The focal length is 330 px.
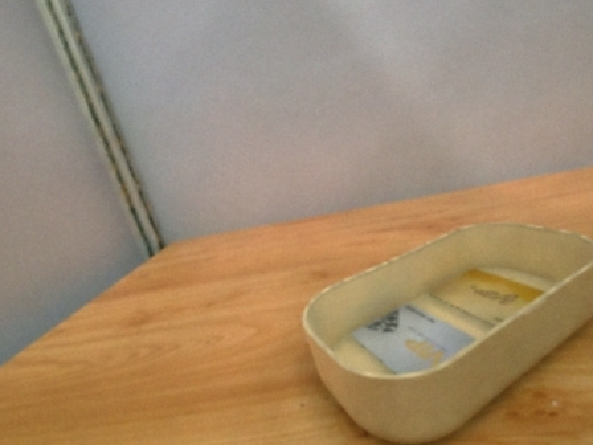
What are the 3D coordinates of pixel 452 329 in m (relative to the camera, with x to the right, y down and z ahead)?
(0.101, 0.070, 0.200)

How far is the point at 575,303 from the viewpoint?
0.164 meters

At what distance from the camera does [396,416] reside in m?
0.135

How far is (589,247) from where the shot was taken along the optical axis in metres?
0.188

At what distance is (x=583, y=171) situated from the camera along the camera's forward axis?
47.2 centimetres

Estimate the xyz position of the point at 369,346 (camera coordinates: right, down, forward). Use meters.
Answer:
(0.049, 0.081, 0.206)

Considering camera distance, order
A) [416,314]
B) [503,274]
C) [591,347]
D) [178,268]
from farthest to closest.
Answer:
[178,268], [503,274], [416,314], [591,347]

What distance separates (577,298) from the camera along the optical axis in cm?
16.4

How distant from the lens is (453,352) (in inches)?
7.08

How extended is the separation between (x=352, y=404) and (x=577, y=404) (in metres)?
0.107

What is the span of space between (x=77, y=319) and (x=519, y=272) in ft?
1.445

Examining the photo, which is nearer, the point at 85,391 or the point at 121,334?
the point at 85,391

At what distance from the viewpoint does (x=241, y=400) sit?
0.203 m

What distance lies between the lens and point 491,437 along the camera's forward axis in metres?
0.135

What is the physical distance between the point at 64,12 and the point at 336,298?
56.7 cm

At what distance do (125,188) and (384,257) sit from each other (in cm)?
45.3

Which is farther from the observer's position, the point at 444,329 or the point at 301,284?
the point at 301,284

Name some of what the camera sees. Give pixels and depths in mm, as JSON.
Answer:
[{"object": "beige oval tray", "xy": [473, 384], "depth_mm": 136}]
